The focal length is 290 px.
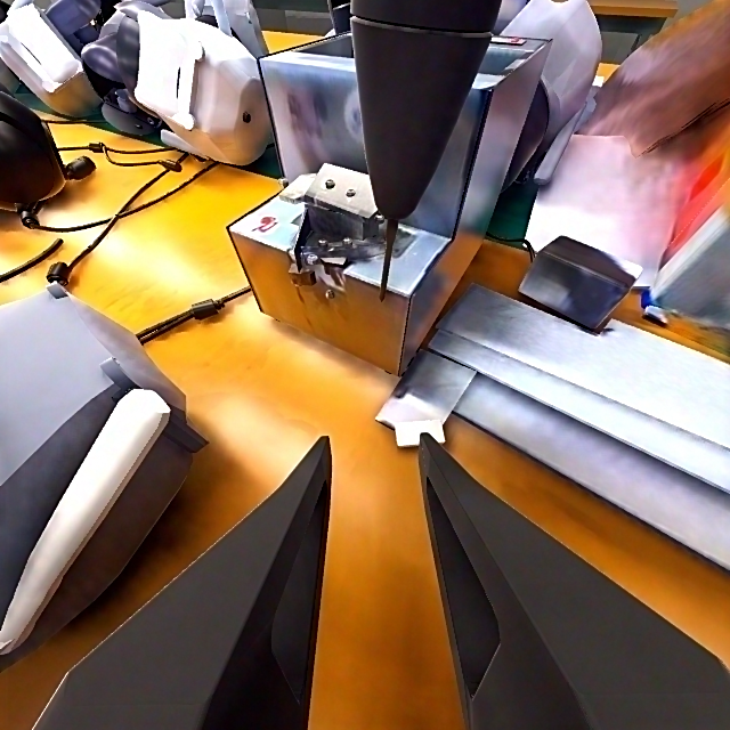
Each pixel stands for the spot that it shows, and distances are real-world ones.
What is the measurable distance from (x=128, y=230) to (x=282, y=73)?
0.895 ft

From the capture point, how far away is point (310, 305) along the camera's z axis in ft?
0.62

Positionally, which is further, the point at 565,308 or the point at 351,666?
the point at 565,308

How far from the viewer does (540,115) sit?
0.28m

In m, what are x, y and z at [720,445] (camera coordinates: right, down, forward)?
(0.195, 0.044, 0.161)

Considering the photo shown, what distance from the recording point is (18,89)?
0.61 m

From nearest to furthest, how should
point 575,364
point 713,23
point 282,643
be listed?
point 282,643
point 575,364
point 713,23

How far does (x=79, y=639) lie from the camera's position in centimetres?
13.0

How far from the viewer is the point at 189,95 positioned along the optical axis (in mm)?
305

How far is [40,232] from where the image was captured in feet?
1.05

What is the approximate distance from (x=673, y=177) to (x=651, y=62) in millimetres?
226

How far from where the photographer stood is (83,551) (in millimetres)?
107

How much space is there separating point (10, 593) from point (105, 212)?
0.40 metres

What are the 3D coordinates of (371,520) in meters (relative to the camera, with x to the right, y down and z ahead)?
(0.003, 0.083, 0.156)

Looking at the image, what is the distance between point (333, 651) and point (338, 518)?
0.05 m

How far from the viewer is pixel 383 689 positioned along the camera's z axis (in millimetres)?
121

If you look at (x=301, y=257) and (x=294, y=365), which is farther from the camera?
(x=294, y=365)

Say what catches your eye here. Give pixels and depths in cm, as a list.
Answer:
- flat rectangular slab (418,397): 18.9 cm
- dark grey angular block (575,267): 21.2 cm
